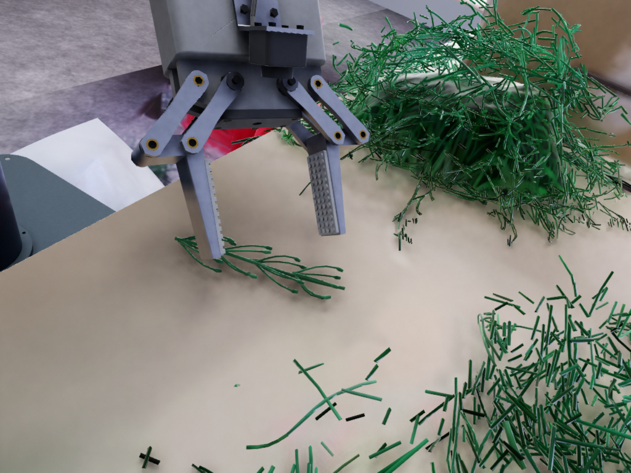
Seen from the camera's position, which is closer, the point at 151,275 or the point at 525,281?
the point at 151,275

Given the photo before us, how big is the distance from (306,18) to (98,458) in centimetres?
25.4

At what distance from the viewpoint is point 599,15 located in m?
0.521

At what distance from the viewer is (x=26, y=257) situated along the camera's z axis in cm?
85.8

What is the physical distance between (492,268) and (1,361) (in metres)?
0.333

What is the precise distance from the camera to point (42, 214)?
3.160 ft

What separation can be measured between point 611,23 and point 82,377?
2.114 feet

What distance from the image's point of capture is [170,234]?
0.963ft

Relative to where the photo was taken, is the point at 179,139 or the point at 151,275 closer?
the point at 179,139

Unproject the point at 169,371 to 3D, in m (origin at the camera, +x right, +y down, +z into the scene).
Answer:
(-0.076, 0.070, 0.224)

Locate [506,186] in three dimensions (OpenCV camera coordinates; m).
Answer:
(0.190, -0.049, 0.432)

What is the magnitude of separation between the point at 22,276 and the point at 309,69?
0.206 m

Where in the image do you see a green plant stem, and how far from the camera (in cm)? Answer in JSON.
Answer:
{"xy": [298, 276], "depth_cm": 28.0}

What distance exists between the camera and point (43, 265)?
25.1 cm

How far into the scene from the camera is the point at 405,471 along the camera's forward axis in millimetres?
217

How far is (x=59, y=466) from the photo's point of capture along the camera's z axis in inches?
7.16

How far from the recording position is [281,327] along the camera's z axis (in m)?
0.262

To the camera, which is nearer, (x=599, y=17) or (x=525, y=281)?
(x=525, y=281)
